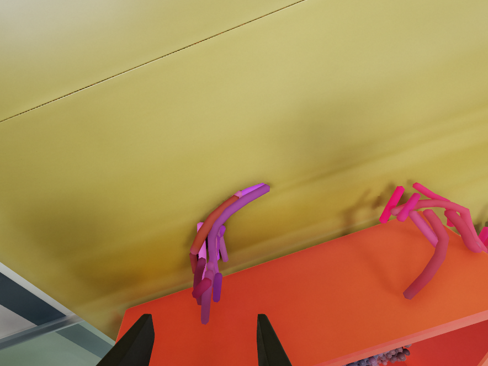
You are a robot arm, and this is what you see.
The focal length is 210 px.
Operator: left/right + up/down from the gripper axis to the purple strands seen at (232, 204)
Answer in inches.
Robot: 0.4 inches right, 1.3 inches up
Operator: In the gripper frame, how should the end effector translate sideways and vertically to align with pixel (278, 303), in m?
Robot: 0.039 meters right, 0.030 meters down
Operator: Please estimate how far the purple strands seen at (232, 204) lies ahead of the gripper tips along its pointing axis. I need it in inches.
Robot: approximately 1.6 inches
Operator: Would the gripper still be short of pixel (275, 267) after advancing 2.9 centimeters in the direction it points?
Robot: yep
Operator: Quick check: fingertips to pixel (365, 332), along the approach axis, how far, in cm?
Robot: approximately 1.2 centimeters
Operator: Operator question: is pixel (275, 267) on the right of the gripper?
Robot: yep
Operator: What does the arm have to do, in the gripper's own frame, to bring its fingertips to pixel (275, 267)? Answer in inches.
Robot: 1.6 inches right, 1.0 inches down, 2.2 inches forward
